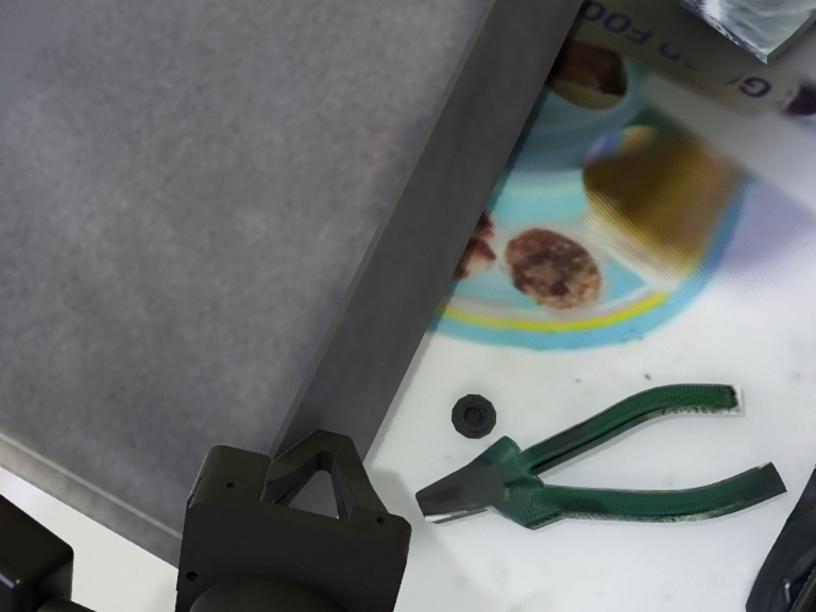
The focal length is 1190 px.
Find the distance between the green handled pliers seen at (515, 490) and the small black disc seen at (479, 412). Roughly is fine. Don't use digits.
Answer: Four centimetres
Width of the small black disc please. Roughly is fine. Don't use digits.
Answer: Two centimetres
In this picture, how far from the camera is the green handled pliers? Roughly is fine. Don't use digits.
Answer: Forty-eight centimetres
